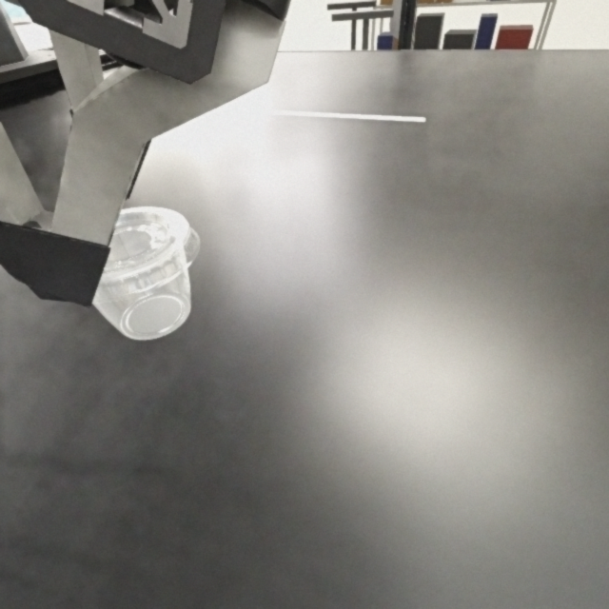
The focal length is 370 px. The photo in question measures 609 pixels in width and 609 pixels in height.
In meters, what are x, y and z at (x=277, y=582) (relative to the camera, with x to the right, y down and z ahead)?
(-0.006, 0.060, 0.079)

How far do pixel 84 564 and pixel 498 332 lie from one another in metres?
0.14

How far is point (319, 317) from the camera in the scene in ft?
0.46

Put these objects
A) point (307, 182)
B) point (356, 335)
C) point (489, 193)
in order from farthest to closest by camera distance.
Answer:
point (307, 182) → point (489, 193) → point (356, 335)

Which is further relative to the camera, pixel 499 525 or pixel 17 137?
pixel 17 137

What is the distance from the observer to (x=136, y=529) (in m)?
0.09

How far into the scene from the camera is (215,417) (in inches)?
4.33

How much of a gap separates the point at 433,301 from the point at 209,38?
12.6cm

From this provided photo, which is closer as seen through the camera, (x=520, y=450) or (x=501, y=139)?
(x=520, y=450)

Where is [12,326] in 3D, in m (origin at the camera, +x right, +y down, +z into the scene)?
(-0.114, 0.009, 0.144)

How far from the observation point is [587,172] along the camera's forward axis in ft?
0.71

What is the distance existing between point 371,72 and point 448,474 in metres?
0.48

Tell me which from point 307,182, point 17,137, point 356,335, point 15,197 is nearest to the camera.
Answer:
point 15,197

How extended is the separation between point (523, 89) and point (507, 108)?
66 millimetres

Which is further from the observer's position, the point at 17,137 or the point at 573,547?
the point at 17,137

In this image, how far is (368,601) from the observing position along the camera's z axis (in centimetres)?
7.6

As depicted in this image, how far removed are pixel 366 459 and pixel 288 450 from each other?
2.1 cm

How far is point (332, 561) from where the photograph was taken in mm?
82

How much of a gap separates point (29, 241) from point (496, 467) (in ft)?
0.39

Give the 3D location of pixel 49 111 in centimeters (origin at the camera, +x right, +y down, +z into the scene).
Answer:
(-27.0, -20.5, 39.3)

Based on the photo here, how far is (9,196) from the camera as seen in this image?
6.9cm

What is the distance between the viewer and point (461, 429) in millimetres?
103

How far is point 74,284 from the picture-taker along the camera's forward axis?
89 mm
